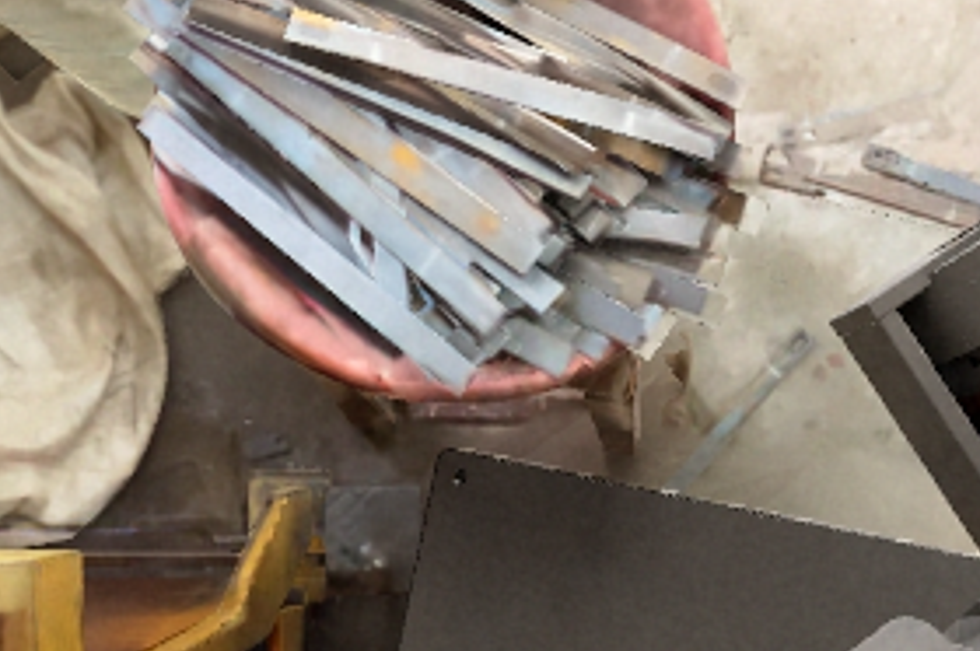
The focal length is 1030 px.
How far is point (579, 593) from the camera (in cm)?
82.5
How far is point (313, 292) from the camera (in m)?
0.697
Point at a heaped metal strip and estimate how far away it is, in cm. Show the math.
Pixel: (551, 292)
Endpoints: (406, 219), (559, 306)
Size in pixels = sqrt((559 - 406)^2 + (306 - 219)^2) = 176 px
Actual size ≈ 11.1 cm
Distance = focal length * actual size / size in pixels = 1030 * 11.1 / 176 = 65.0 cm
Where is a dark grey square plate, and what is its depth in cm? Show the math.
Pixel: (383, 547)
Endpoints: (360, 486), (360, 595)
Size in pixels = 595 - 486 = 109 px
Actual size ≈ 11.4 cm
Distance = focal length * actual size / size in pixels = 1030 * 11.4 / 109 = 107.7 cm
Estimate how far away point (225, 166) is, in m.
0.660
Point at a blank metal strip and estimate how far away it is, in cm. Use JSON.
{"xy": [225, 15], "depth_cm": 64.2}
